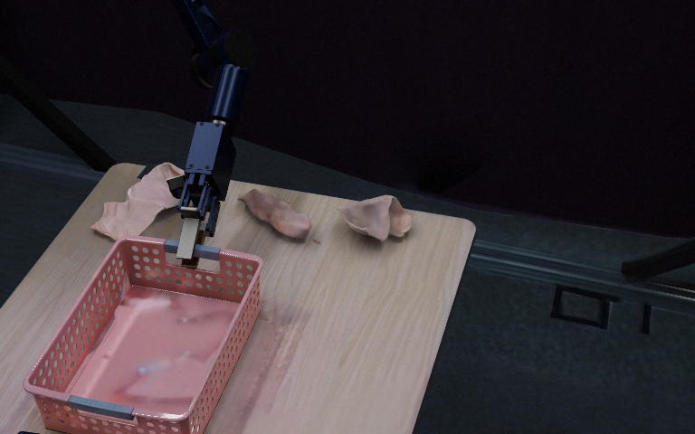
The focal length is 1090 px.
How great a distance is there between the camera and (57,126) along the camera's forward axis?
2.725m

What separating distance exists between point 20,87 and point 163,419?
166.3 cm

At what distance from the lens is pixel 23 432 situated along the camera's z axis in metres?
1.023

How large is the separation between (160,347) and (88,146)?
1.425m

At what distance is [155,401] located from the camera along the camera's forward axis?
1360 millimetres

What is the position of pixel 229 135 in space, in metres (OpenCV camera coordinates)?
(-0.166, -0.115, 1.539)

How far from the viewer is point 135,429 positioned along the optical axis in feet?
4.198

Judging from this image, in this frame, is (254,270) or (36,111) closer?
(254,270)

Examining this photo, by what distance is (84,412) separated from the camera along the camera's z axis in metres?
1.348

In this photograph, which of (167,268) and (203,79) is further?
(203,79)

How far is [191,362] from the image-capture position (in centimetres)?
141.2

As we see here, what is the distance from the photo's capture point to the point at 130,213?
5.418 ft

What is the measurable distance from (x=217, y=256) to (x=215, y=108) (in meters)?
0.222

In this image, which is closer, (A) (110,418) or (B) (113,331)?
(A) (110,418)

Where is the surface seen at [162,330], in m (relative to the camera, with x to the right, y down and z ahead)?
(-0.247, 0.152, 1.459)

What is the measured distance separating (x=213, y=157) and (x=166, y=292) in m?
0.200

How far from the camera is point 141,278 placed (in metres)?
1.519
